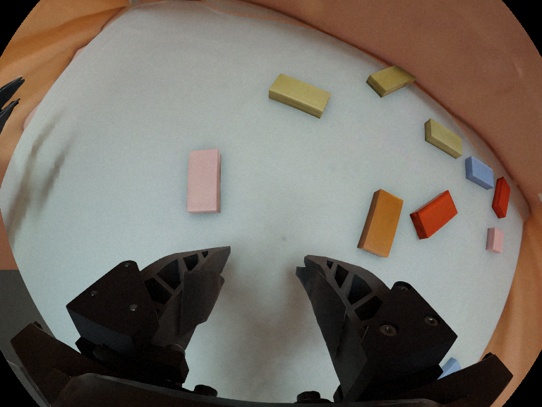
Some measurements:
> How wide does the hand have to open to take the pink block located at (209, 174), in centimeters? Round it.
3
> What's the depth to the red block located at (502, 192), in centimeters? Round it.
17
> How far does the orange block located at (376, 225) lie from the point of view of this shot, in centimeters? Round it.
17
